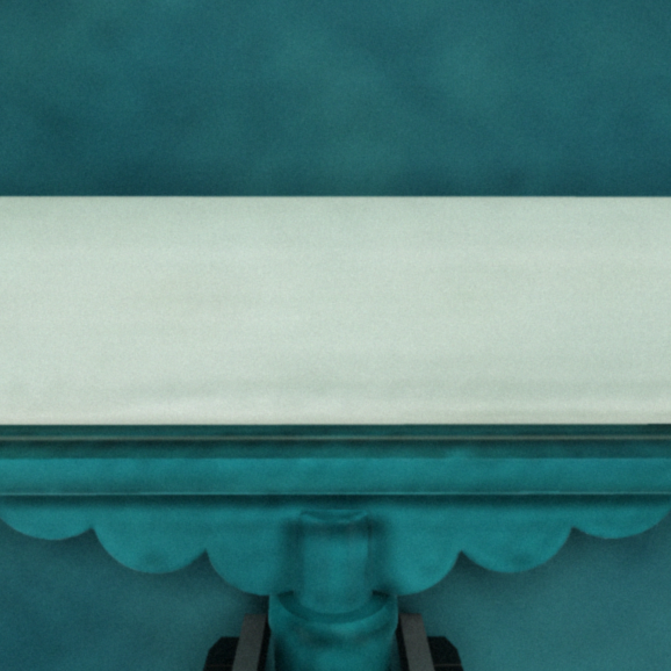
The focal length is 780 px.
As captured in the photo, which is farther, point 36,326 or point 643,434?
point 643,434

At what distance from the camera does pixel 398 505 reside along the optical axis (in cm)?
15.9

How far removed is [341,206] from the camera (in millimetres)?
142

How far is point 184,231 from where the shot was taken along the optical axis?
13.5cm

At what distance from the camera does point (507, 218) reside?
0.138m

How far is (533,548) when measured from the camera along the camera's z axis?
161 millimetres

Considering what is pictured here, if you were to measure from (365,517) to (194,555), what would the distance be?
0.117ft

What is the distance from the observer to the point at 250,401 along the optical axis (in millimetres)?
139

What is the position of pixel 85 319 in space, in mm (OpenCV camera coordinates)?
(-42, -3, 131)

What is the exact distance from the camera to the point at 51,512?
158mm

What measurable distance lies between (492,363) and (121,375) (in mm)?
63

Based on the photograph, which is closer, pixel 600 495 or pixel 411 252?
pixel 411 252

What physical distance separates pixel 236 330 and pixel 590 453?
6.8 cm

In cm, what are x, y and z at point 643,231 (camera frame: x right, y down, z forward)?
(5.4, -1.8, 13.6)

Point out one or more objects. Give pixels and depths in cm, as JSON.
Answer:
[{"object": "lint roller", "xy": [143, 356], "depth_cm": 13.3}]

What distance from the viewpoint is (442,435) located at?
155 millimetres

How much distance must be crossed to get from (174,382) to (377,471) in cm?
4.0
